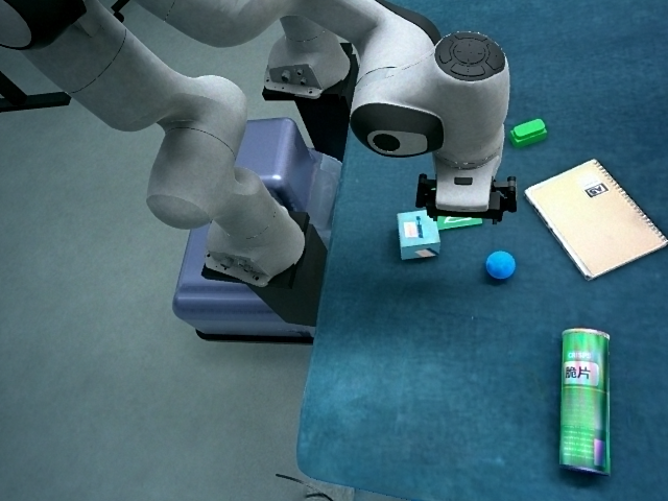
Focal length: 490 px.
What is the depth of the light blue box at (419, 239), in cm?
95.9
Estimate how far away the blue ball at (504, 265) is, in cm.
84.5
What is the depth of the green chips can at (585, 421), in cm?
72.3
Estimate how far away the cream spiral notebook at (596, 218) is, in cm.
93.6
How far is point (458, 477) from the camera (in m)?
0.789
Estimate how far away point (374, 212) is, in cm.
104.0
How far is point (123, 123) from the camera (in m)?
0.625
